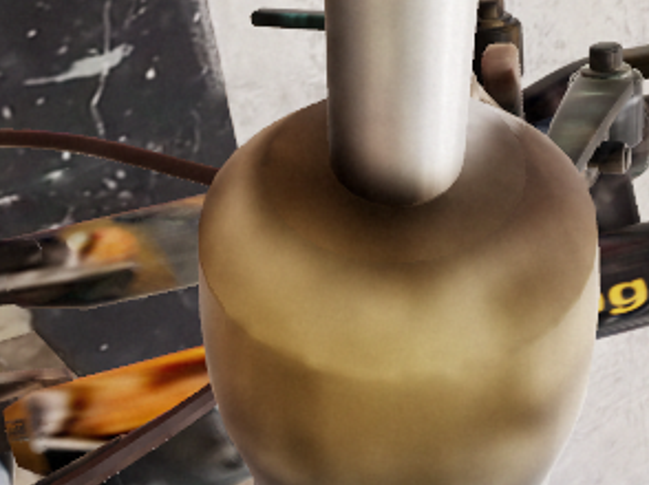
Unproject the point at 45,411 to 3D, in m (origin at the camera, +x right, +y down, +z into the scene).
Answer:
(-0.073, 0.044, 0.298)

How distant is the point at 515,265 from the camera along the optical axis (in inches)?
2.26

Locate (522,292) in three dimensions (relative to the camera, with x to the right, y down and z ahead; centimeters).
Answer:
(1.0, 0.3, 5.7)

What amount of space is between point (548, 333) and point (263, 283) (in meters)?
0.015

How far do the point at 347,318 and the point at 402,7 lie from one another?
0.016 m

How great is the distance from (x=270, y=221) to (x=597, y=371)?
90.3 centimetres

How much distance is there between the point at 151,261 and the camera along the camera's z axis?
39.6 cm

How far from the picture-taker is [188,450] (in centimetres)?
26.1

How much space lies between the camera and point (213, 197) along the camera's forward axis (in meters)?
0.065

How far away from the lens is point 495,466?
0.062 m

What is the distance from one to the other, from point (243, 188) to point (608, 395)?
3.028 feet

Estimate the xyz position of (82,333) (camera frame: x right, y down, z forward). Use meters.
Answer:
(-0.155, 0.059, 0.732)

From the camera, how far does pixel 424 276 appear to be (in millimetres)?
56

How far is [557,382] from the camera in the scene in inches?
2.40

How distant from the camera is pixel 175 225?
0.399m

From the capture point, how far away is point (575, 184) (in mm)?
63
